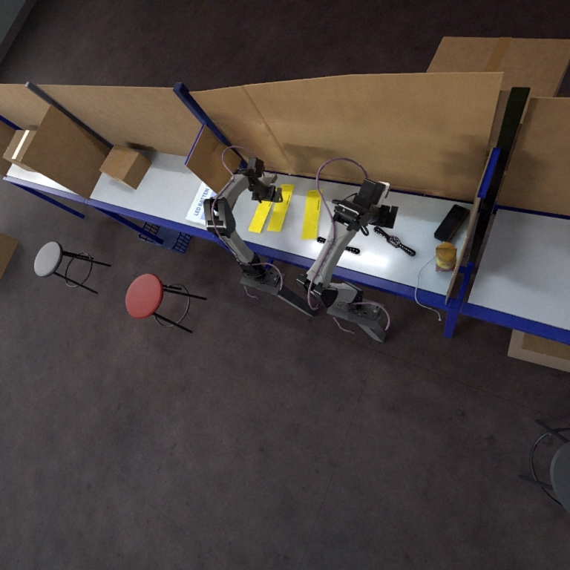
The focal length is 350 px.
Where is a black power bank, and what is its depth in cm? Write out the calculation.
Pixel: (444, 229)
Endpoints: (440, 240), (463, 207)
Apparent size = sqrt((463 - 440)**2 + (240 - 207)**2) = 40 px
Actual size ~ 15.3 cm
Distance from the camera = focal length * actual size / apparent size = 350 * 15.3 / 40 = 133.9 cm
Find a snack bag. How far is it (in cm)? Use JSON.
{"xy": [449, 264], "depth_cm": 121.5}
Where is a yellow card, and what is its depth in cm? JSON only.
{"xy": [281, 208], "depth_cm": 168.7}
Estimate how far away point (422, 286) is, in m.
1.332
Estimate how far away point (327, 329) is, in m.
2.198
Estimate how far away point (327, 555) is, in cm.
184.7
